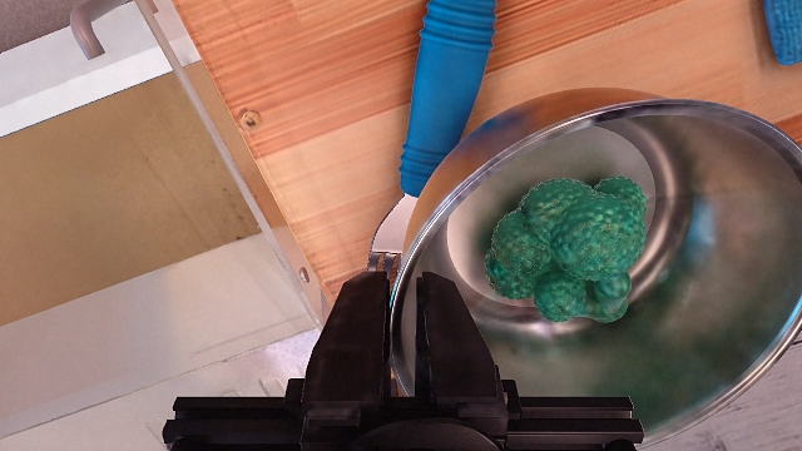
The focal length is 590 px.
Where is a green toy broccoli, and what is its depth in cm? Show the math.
Pixel: (590, 238)
Endpoints: (491, 249), (643, 249)
Span in pixels = 643 - 491 = 152 px
Actual span ≈ 4.3 cm
Distance from the camera = focal length × actual span / span in pixels = 590 × 4.3 / 152 = 16.7 cm
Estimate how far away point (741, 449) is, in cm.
24.6
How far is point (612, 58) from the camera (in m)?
0.215
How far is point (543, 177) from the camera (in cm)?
18.9
